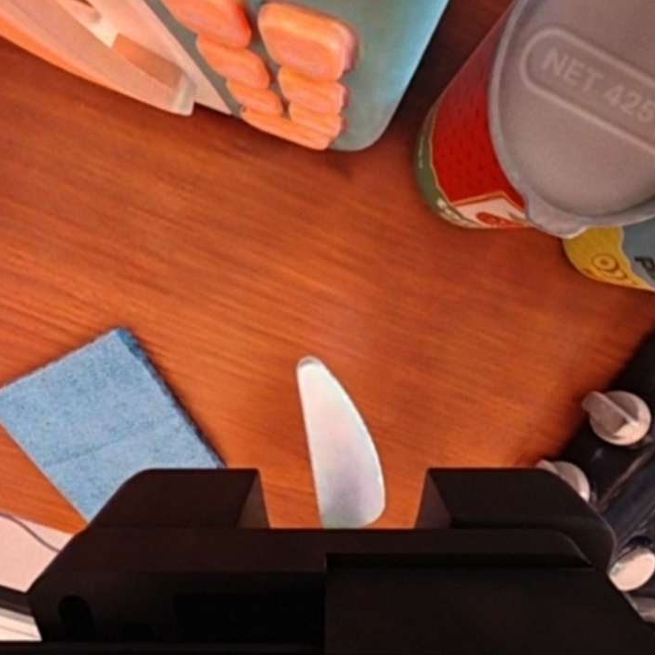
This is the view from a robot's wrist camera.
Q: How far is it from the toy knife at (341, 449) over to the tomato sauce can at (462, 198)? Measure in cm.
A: 10.2
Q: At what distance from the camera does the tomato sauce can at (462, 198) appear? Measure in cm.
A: 11.5
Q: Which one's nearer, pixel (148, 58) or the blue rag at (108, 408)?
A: pixel (148, 58)
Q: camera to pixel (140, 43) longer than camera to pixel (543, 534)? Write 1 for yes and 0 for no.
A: 1
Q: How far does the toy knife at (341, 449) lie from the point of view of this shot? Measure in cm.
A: 12.1
